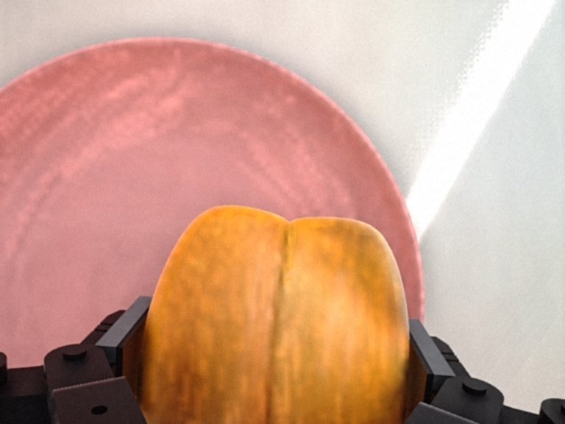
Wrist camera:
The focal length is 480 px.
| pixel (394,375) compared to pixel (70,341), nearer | pixel (394,375) |
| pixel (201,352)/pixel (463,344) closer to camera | pixel (201,352) |
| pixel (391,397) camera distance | 4.5 inches |
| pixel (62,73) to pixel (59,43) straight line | 1.4 inches |
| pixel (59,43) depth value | 8.3 inches |
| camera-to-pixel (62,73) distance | 7.2 inches |
